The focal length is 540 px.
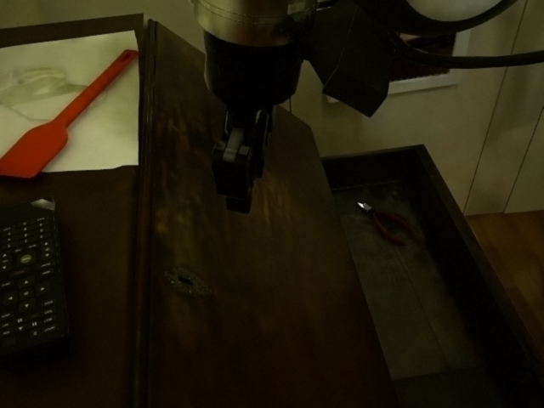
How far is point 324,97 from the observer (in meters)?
1.499

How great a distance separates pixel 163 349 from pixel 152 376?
27mm

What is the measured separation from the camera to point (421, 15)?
0.255 m

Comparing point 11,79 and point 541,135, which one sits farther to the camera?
point 541,135

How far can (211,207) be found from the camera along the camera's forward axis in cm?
59.6

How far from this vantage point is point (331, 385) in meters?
0.546

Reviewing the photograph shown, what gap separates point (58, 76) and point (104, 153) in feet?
0.595

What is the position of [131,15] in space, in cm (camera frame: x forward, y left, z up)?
(81.9, 21.4, 28.6)

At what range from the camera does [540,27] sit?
1390mm

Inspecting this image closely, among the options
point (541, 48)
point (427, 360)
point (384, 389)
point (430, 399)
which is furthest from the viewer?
point (541, 48)

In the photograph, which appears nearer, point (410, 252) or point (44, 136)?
point (44, 136)

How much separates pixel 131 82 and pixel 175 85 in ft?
0.204

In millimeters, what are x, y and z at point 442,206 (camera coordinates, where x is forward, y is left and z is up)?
(908, -287, -5)

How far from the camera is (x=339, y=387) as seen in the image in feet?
1.815

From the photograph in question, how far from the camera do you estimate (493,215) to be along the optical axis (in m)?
1.917

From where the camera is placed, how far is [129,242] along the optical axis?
491 mm

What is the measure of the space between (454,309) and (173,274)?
0.534 m
